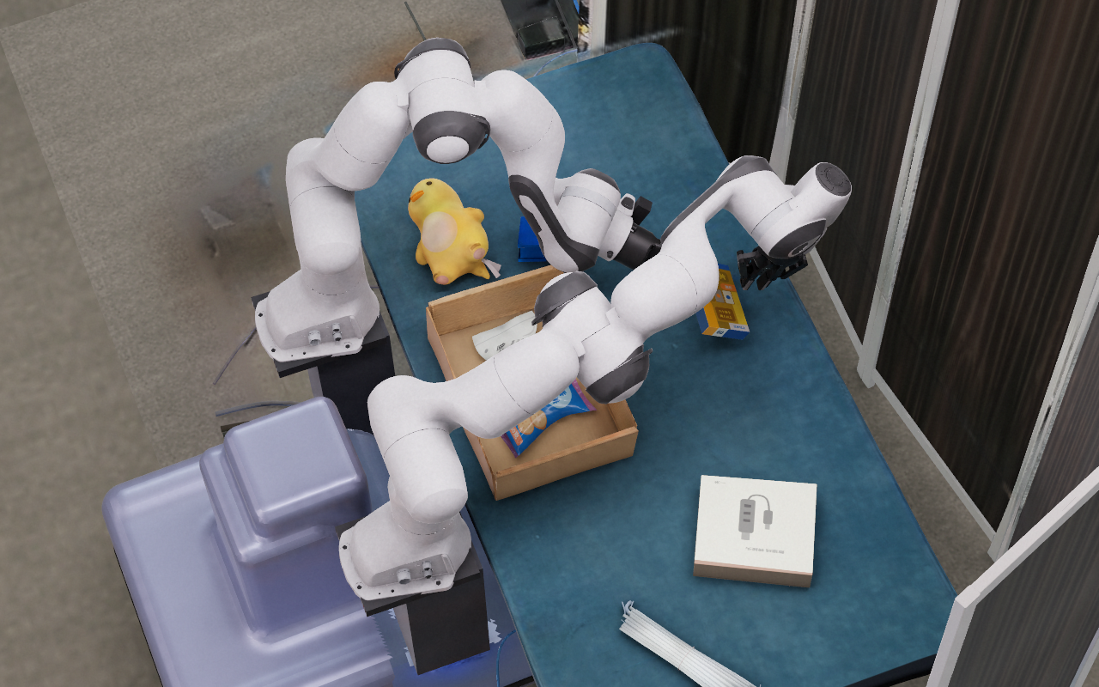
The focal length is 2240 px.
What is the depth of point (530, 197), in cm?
368.9
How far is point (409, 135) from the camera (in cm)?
428.8
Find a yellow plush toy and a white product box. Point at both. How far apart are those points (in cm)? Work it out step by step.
Yellow plush toy: pixel (460, 243), depth: about 402.9 cm
White product box: pixel (735, 508), depth: about 380.3 cm
Difference across the image: about 66.2 cm
Depth difference = 402.9 - 380.3 = 22.6 cm
Total distance = sqrt(difference across the image^2 + depth difference^2) = sqrt(66.2^2 + 22.6^2) = 70.0 cm
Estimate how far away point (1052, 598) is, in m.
3.071
